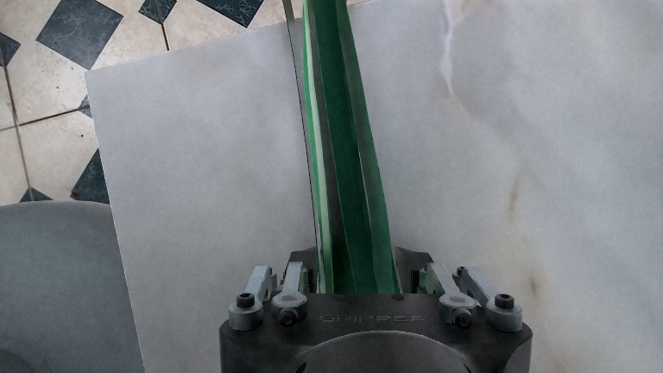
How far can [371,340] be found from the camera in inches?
3.46

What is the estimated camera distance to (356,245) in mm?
176

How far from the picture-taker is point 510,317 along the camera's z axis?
0.371 ft

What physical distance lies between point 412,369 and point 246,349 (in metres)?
0.051

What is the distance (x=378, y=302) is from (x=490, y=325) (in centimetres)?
3.6

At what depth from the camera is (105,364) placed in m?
0.423

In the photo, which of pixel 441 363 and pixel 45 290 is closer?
pixel 441 363

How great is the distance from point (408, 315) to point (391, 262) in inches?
2.09

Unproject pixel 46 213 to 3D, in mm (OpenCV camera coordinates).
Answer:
(-334, 32, 465)

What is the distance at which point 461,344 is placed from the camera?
109 millimetres

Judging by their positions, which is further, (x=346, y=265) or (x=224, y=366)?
(x=346, y=265)

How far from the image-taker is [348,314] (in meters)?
0.127

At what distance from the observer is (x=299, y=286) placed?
0.134m

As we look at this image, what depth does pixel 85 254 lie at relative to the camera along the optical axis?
0.443m

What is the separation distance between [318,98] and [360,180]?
0.229 feet

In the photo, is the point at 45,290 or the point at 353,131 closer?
the point at 353,131

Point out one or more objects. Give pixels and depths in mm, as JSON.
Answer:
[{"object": "green strip", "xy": [360, 243], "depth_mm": 179}]

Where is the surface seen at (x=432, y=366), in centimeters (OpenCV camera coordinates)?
(2.0, 3.6, 8.0)
